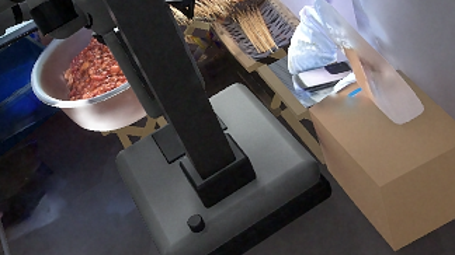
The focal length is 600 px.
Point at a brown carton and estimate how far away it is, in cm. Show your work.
Position in the image: (430, 192)
Edges: (346, 84), (452, 219)
Size in the image = √((452 - 346)² + (219 - 84)²) = 172 px
True size ≈ 43.3 cm
Depth = focal length × true size / size in the image = 600 × 43.3 / 172 = 151.0 cm
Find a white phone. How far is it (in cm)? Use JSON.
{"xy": [306, 77], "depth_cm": 173.3}
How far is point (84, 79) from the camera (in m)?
1.96
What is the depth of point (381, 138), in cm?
145.0
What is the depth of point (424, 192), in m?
1.42
